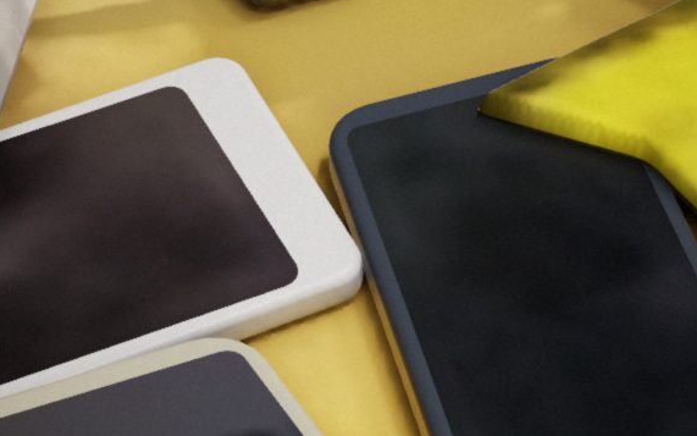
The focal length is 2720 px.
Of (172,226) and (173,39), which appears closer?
(172,226)

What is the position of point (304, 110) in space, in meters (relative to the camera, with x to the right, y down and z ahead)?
(-0.009, -0.023, 0.573)

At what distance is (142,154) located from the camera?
55.2 cm

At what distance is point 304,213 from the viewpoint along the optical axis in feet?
1.77

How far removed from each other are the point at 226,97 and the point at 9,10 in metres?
0.05

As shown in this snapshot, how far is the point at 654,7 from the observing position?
594mm

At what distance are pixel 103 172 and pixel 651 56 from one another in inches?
4.49

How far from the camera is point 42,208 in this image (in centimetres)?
54.2

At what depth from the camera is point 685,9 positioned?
56.6 cm

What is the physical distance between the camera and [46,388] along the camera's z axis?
0.50 metres

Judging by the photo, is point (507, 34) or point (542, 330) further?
point (507, 34)

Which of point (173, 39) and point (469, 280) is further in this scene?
point (173, 39)

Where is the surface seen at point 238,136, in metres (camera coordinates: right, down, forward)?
(-0.022, -0.017, 0.556)

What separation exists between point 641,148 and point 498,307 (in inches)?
1.96

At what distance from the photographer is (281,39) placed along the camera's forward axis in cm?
58.9

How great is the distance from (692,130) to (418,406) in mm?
86

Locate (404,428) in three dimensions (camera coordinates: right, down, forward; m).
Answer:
(0.011, 0.039, 0.510)

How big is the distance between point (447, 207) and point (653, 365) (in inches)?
2.24

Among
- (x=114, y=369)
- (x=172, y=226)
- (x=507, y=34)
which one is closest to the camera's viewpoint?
(x=114, y=369)

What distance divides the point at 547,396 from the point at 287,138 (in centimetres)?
8.9

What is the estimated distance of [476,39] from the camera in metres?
0.59

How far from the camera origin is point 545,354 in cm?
50.7

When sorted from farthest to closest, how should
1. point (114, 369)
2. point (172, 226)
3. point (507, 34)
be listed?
1. point (507, 34)
2. point (172, 226)
3. point (114, 369)
